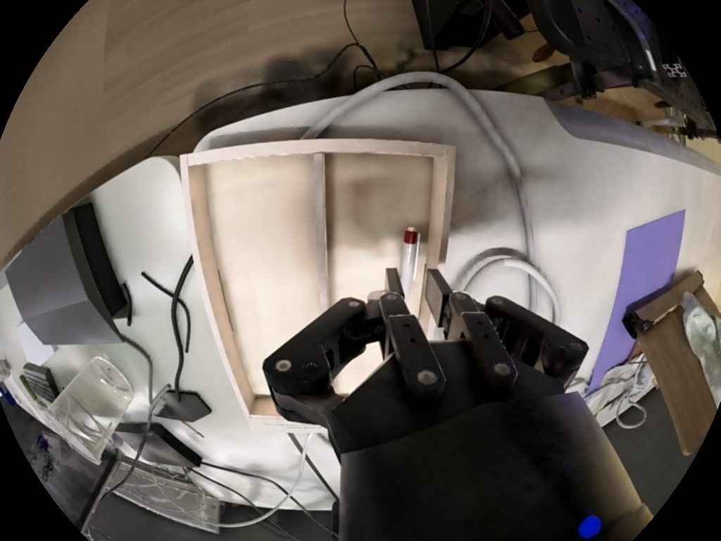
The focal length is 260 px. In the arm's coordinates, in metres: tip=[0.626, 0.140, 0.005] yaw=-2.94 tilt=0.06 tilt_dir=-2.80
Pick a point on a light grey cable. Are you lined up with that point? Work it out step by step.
Light grey cable: pixel (310, 133)
Spot straight below the gripper: (399, 260)
Offset right in the picture ≈ -0.066 m
Offset up in the picture ≈ 0.098 m
Picture right, in the arm's axes = (cos(yaw), sin(yaw)) = (cos(-2.94), sin(-2.94)) = (-0.980, -0.200)
Picture up, in the arm's axes = (-sin(yaw), cos(yaw)) = (0.200, -0.980)
Move = offset right × picture right + offset up × picture up = -0.066 × (-0.980, -0.200) + 0.098 × (0.200, -0.980) = (0.084, -0.083) m
Goal = tip + move = (0.626, 0.140) + (0.084, -0.083) = (0.710, 0.057) m
Length of the move = √(0.084² + (-0.083)²) = 0.118 m
Lined up (within 0.02 m)? 0.118 ≥ 0.02, so no
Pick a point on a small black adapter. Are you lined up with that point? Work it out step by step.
Small black adapter: pixel (171, 407)
Spot straight below the gripper: (399, 260)
Offset right in the picture ≈ -0.306 m
Offset up in the picture ≈ -0.215 m
Picture right, in the arm's axes = (cos(yaw), sin(yaw)) = (cos(-2.94), sin(-2.94)) = (-0.980, -0.200)
Picture up, in the arm's axes = (-sin(yaw), cos(yaw)) = (0.200, -0.980)
Move = offset right × picture right + offset up × picture up = -0.306 × (-0.980, -0.200) + (-0.215) × (0.200, -0.980) = (0.257, 0.272) m
Goal = tip + move = (0.626, 0.140) + (0.257, 0.272) = (0.883, 0.412) m
Length of the move = √(0.257² + 0.272²) = 0.374 m
Lined up (within 0.02 m)? 0.374 ≥ 0.02, so no
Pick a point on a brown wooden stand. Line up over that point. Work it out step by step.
Brown wooden stand: pixel (651, 325)
Spot straight below the gripper: (399, 260)
Offset right in the picture ≈ 0.421 m
Offset up in the picture ≈ -0.092 m
Picture right, in the arm's axes = (cos(yaw), sin(yaw)) = (cos(-2.94), sin(-2.94)) = (-0.980, -0.200)
Picture up, in the arm's axes = (-sin(yaw), cos(yaw)) = (0.200, -0.980)
Move = offset right × picture right + offset up × picture up = 0.421 × (-0.980, -0.200) + (-0.092) × (0.200, -0.980) = (-0.431, 0.006) m
Goal = tip + move = (0.626, 0.140) + (-0.431, 0.006) = (0.195, 0.146) m
Length of the move = √((-0.431)² + 0.006²) = 0.431 m
Lined up before the move (within 0.02 m)? 0.431 ≥ 0.02, so no
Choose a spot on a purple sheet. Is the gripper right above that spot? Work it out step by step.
Purple sheet: pixel (637, 277)
Spot straight below the gripper: (399, 260)
Offset right in the picture ≈ 0.389 m
Offset up in the picture ≈ -0.031 m
Picture right, in the arm's axes = (cos(yaw), sin(yaw)) = (cos(-2.94), sin(-2.94)) = (-0.980, -0.200)
Picture up, in the arm's axes = (-sin(yaw), cos(yaw)) = (0.200, -0.980)
Move = offset right × picture right + offset up × picture up = 0.389 × (-0.980, -0.200) + (-0.031) × (0.200, -0.980) = (-0.387, -0.047) m
Goal = tip + move = (0.626, 0.140) + (-0.387, -0.047) = (0.239, 0.093) m
Length of the move = √((-0.387)² + (-0.047)²) = 0.390 m
Lined up (within 0.02 m)? 0.390 ≥ 0.02, so no
